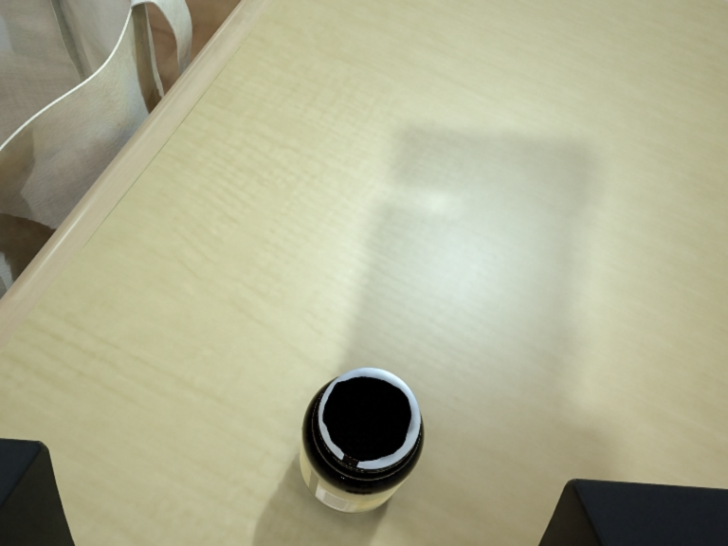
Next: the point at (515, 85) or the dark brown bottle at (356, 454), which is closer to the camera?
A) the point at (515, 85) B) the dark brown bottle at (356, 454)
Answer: B)
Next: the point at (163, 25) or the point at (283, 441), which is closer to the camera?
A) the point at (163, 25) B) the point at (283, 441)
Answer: B)
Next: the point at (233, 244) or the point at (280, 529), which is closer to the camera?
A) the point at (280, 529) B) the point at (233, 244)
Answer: A)
